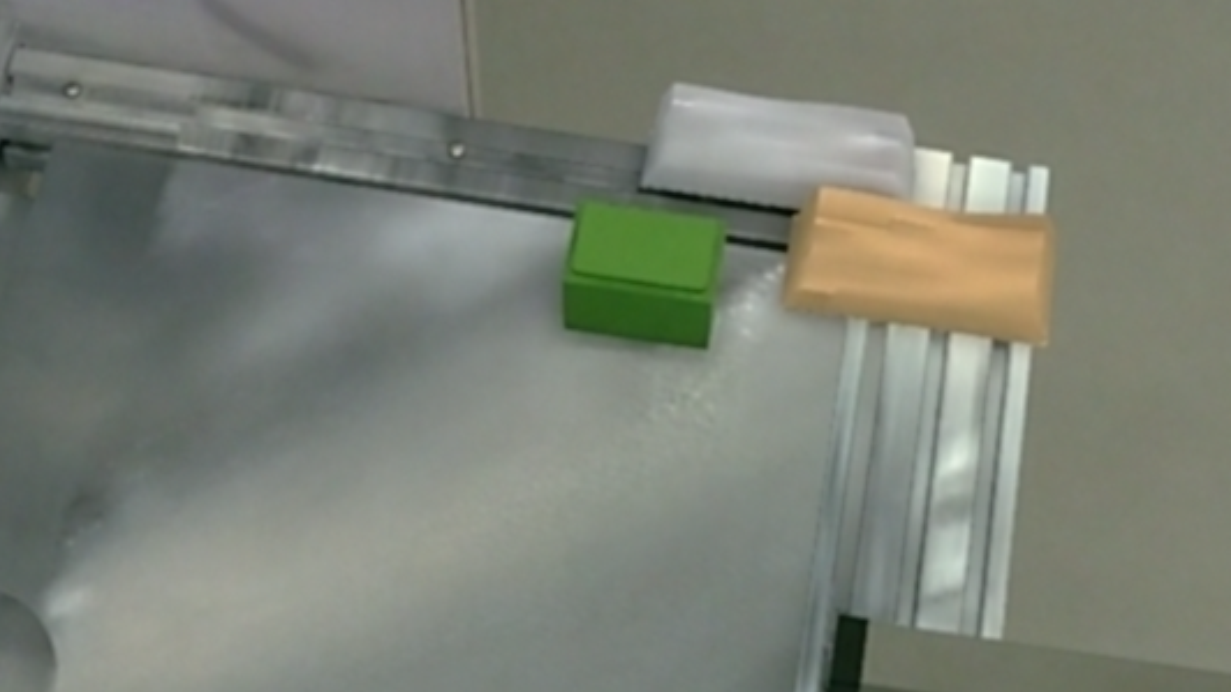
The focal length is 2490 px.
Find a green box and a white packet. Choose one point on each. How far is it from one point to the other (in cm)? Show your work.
Green box: pixel (683, 260), depth ≈ 114.5 cm
White packet: pixel (769, 146), depth ≈ 120.0 cm
Difference across the image ≈ 6.6 cm
Depth difference = 120.0 - 114.5 = 5.5 cm
Distance = √(difference across the image² + depth difference²) = √(6.6² + 5.5²) = 8.6 cm
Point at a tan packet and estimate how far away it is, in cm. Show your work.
Location: (926, 267)
Edges: (789, 242), (1052, 281)
Span in the image = √((1052 - 789)² + (281 - 242)²) = 266 px
Real span ≈ 12.7 cm
Depth = focal length · real span / span in the image = 2490 · 12.7 / 266 = 118.9 cm
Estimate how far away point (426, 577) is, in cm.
111.3
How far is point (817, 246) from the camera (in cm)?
118.0
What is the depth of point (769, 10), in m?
2.207
